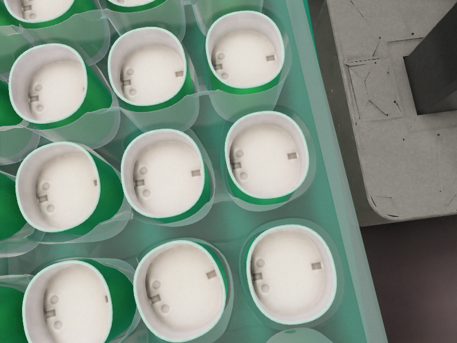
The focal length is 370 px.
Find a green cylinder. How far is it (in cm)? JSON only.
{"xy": [172, 162], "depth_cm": 13.7}
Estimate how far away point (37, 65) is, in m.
0.143
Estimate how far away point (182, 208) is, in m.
0.134
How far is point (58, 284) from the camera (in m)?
0.129
